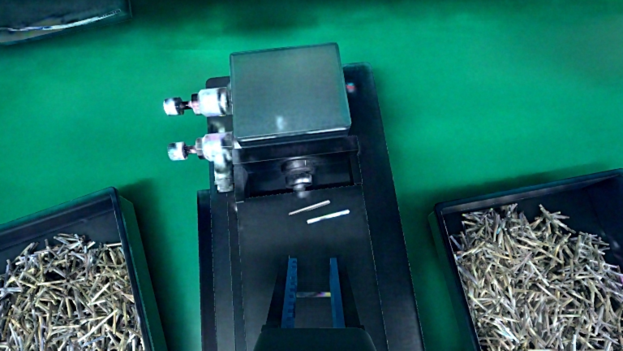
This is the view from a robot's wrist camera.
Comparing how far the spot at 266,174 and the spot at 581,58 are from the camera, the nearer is the spot at 266,174.
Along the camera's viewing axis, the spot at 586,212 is 30.8 centimeters out.
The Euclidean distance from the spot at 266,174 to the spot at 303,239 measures 5.2 centimeters.
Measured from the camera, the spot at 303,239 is 18.0 centimeters away.
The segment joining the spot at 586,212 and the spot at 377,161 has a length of 22.4 centimeters.
